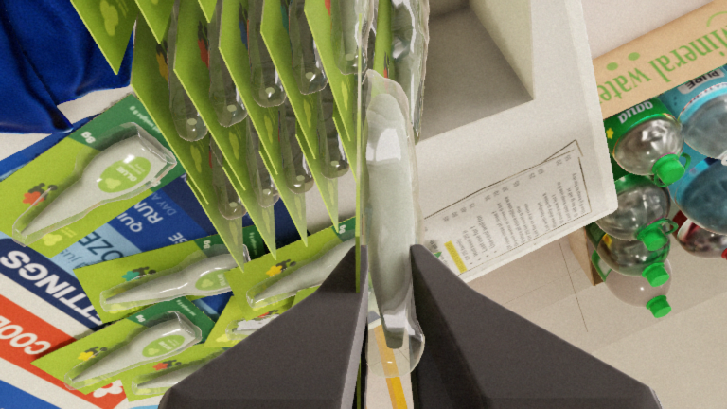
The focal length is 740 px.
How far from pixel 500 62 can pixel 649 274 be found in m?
1.609

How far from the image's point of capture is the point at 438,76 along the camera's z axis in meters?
0.352

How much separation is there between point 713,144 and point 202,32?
1.472m

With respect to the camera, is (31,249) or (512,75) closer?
(512,75)

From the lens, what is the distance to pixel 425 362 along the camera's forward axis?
0.137m

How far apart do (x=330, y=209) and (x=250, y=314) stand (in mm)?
226

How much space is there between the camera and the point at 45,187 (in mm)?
391

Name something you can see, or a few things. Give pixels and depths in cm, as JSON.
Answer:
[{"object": "green glue packet", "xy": [396, 170], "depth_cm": 16.8}]

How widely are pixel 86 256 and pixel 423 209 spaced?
0.217 meters

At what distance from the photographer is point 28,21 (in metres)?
0.288

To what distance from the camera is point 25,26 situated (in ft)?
0.947

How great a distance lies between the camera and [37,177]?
1.262ft

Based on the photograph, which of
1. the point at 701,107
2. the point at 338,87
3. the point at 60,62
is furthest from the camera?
the point at 701,107

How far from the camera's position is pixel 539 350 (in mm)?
89

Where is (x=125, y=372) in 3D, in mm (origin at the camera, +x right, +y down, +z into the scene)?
(-172, 122, 534)

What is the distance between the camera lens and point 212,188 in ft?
0.940

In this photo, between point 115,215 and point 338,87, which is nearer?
point 338,87

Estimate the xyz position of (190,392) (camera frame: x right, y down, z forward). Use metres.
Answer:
(-0.018, 0.020, 0.078)
